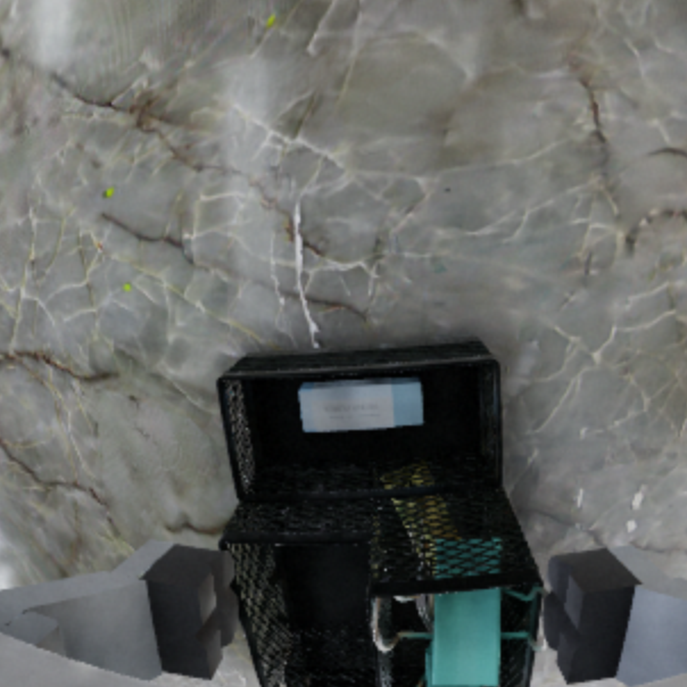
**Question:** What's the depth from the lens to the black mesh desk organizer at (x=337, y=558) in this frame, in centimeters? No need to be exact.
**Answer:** 24 cm.

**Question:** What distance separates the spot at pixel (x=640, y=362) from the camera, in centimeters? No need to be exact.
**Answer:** 21 cm.

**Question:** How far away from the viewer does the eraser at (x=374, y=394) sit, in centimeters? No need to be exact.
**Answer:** 21 cm.

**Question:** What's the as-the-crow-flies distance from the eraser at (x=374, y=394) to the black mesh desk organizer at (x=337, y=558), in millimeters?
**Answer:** 92 mm.

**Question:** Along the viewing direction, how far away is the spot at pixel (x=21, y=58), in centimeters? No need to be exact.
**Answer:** 20 cm.

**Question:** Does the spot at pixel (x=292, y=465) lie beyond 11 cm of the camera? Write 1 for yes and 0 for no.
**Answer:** 1

